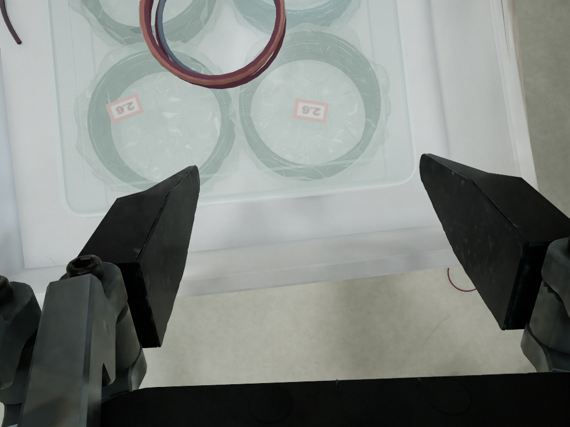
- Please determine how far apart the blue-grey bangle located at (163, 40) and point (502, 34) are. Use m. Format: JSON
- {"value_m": 0.133}
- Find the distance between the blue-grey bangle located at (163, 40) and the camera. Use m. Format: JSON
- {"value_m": 0.177}
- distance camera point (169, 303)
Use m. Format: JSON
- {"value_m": 0.095}
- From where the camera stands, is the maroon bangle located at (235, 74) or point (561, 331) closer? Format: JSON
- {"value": "point (561, 331)"}
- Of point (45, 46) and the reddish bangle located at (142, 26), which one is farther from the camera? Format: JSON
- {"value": "point (45, 46)"}
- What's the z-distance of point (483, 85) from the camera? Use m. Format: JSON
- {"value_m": 0.184}
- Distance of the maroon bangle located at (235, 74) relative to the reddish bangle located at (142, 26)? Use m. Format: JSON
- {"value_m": 0.040}
